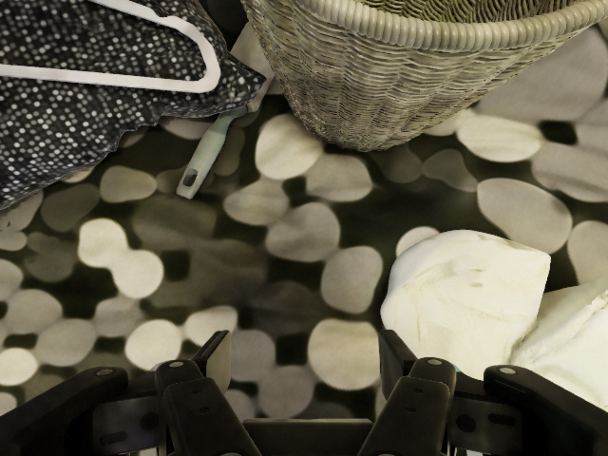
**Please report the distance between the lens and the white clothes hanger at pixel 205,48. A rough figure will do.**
About 13 inches

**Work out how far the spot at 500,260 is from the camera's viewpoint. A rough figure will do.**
About 13 inches

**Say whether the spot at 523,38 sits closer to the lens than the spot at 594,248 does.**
Yes

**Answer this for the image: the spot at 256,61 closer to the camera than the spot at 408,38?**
No

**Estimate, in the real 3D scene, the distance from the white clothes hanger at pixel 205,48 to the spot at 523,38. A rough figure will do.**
About 11 inches

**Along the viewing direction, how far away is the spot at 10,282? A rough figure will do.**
About 15 inches

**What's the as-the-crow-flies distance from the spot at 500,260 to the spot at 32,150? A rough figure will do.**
About 17 inches

